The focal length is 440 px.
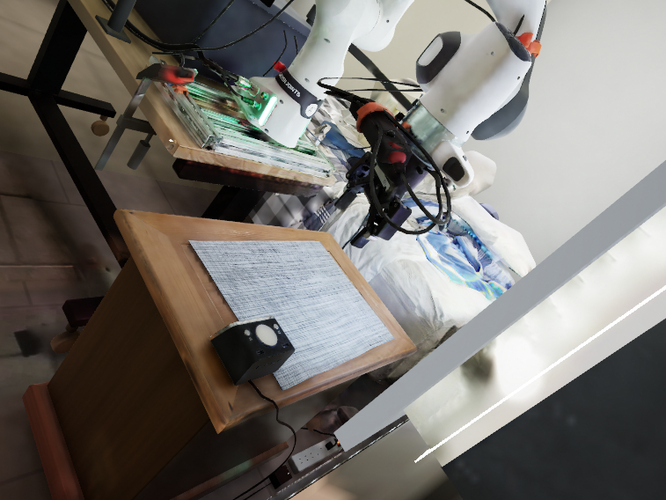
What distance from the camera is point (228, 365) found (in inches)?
25.42

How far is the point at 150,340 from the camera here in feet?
2.540

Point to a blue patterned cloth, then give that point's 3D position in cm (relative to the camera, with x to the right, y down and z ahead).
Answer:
(446, 257), at (45.7, 3.1, 176.2)

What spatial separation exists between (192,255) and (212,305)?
11.8 cm

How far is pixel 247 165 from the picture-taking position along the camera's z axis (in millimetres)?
1036

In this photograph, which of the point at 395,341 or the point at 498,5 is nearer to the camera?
the point at 498,5

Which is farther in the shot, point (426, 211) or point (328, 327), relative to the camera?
point (328, 327)

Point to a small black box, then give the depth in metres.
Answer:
[266,347], 0.654 metres

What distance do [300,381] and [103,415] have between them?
16.70 inches

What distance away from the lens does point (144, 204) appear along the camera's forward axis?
1.889 m

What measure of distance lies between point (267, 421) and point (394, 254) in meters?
0.716

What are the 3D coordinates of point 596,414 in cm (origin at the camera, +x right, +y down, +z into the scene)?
(32.5, 20.2, 53.9)

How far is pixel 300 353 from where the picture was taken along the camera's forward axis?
79.9 cm

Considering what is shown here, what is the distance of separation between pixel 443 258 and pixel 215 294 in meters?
1.159

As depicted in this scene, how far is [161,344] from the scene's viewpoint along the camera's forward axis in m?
0.756

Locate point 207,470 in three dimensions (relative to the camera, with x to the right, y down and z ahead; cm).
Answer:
(-28.3, 49.6, 98.0)

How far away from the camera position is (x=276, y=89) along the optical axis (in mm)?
1042

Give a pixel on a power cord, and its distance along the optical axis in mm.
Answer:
[277, 476], 1318 mm

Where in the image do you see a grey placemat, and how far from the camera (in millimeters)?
[333,319], 958 millimeters

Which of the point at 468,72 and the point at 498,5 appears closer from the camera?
the point at 468,72

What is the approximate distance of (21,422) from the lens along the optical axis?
1.012 metres
